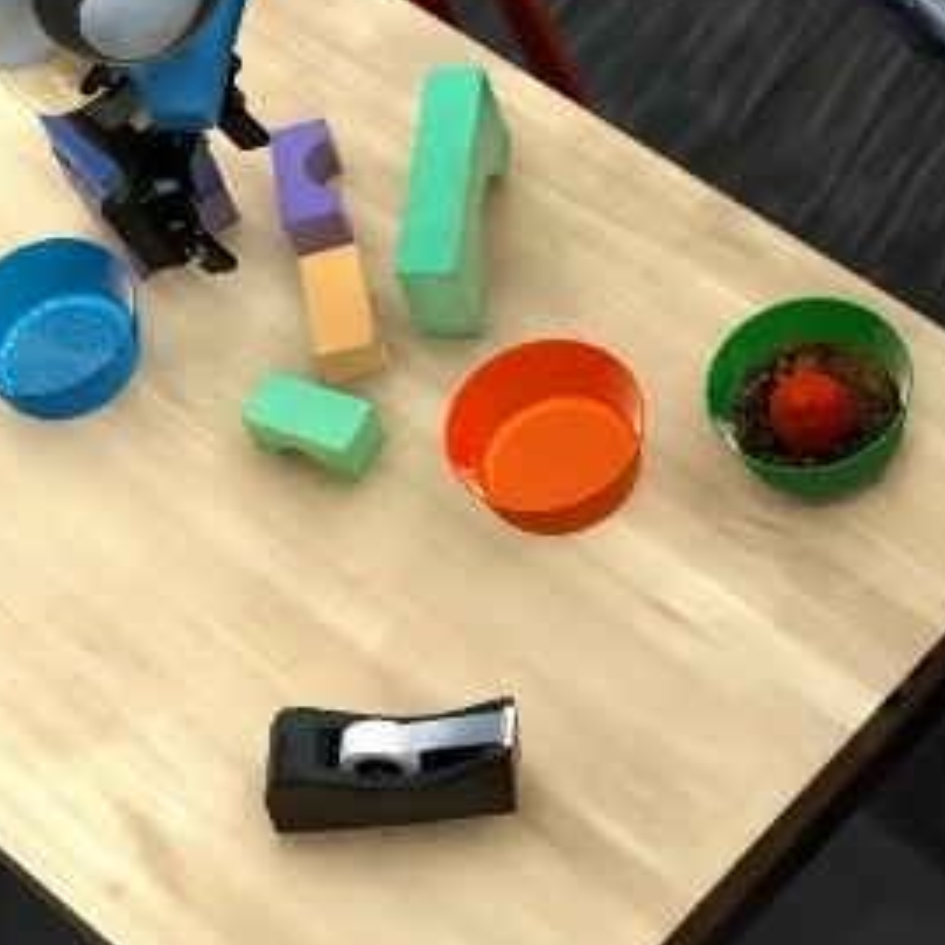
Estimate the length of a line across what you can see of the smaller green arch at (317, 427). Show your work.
True size ≈ 8.5 cm
Opposite edges: (248, 402), (381, 450)
Size in pixels = √((381 - 248)² + (450 - 402)²) = 141 px
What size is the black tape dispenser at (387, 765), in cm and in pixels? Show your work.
True size ≈ 14.5 cm
Opposite edges: (266, 771), (521, 759)
Size in pixels = √((521 - 266)² + (771 - 759)²) = 255 px
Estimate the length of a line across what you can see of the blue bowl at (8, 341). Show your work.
True size ≈ 12.1 cm
Opposite edges: (47, 238), (47, 419)
Size in pixels = 419 - 238 = 181 px
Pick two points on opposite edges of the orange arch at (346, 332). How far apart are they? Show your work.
True size ≈ 8.4 cm
Opposite edges: (331, 249), (356, 380)
Size in pixels = √((356 - 331)² + (380 - 249)²) = 133 px
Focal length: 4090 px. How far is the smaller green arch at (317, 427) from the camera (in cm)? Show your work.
Distance from the camera = focal length × true size / size in pixels = 4090 × 8.5 / 141 = 246.6 cm
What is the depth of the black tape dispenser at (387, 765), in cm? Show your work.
Distance from the camera = focal length × true size / size in pixels = 4090 × 14.5 / 255 = 232.6 cm
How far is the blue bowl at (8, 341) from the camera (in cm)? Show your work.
Distance from the camera = focal length × true size / size in pixels = 4090 × 12.1 / 181 = 273.4 cm
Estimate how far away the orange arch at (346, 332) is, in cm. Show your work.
Distance from the camera = focal length × true size / size in pixels = 4090 × 8.4 / 133 = 258.3 cm
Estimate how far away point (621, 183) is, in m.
2.542
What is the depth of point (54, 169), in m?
2.692
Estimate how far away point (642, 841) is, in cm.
228.2
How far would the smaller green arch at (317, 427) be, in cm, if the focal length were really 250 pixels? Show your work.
Distance from the camera = focal length × true size / size in pixels = 250 × 8.5 / 141 = 15.1 cm
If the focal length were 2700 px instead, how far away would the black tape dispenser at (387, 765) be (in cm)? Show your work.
Distance from the camera = focal length × true size / size in pixels = 2700 × 14.5 / 255 = 153.5 cm
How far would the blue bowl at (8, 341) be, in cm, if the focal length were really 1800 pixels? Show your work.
Distance from the camera = focal length × true size / size in pixels = 1800 × 12.1 / 181 = 120.3 cm
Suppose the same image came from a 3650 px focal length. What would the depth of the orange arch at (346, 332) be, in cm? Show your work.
Distance from the camera = focal length × true size / size in pixels = 3650 × 8.4 / 133 = 230.5 cm
